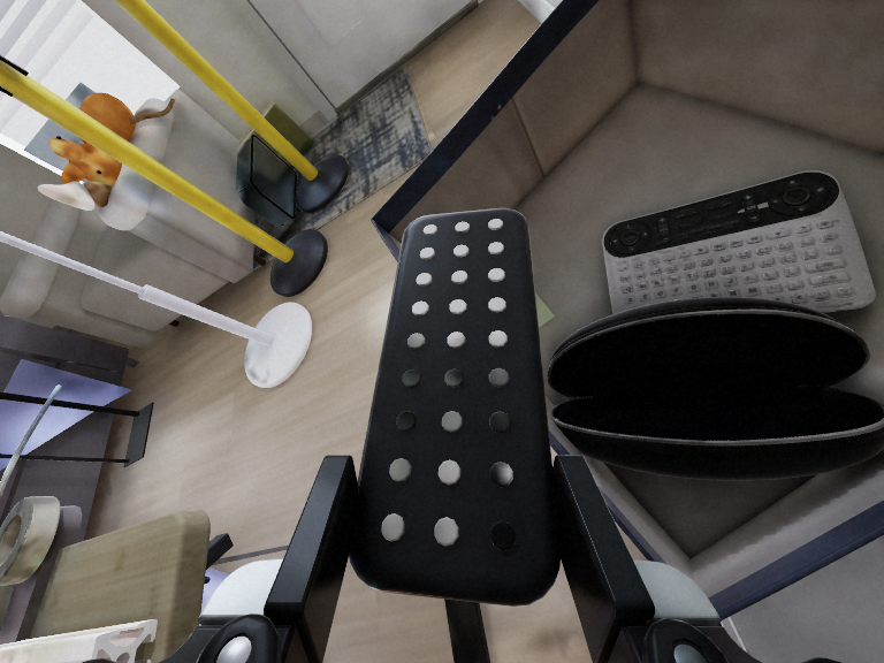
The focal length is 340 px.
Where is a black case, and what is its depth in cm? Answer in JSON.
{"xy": [700, 417], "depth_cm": 21.9}
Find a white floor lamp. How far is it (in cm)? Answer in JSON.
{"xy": [271, 363], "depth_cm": 139.7}
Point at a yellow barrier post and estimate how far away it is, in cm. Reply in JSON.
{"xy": [284, 280], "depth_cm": 154.7}
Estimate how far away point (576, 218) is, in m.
0.321
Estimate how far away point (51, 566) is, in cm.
36.8
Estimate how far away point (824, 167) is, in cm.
23.5
